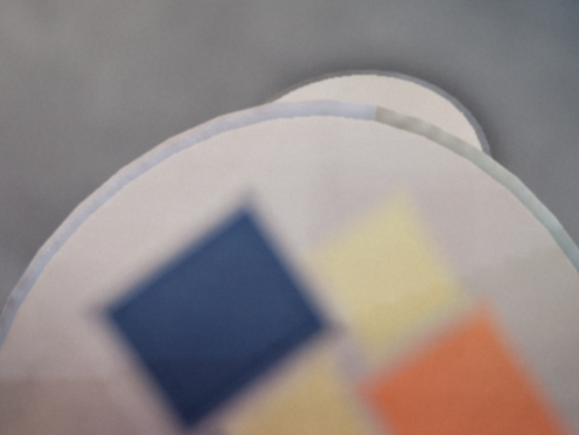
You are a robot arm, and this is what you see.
Prompt: Estimate how far from the lens the spot at pixel (370, 186) is.
(A) 0.07 metres
(B) 0.49 metres
(C) 0.13 metres
(D) 0.25 metres
Response: A

Prompt: What's the as-the-crow-flies distance from the spot at pixel (237, 399) to the spot at pixel (37, 294)?
(A) 0.02 metres
(B) 0.01 metres
(C) 0.04 metres
(D) 0.06 metres
Response: A

Prompt: Based on this photo, what's the distance between the spot at pixel (83, 282) and the spot at pixel (155, 181)?
Response: 0.01 metres

Prompt: Is the gap between the camera and the spot at pixel (237, 399) smaller than 0.1 metres?
(A) No
(B) Yes
Response: B

Prompt: I'm checking: the spot at pixel (501, 425) further than 0.031 metres from the camera?
(A) Yes
(B) No
Response: A

Prompt: Estimate depth: the spot at pixel (155, 181).
Response: 0.07 metres

Prompt: Guess how far the spot at pixel (171, 161) is from the lens.
(A) 0.07 metres
(B) 0.12 metres
Response: A

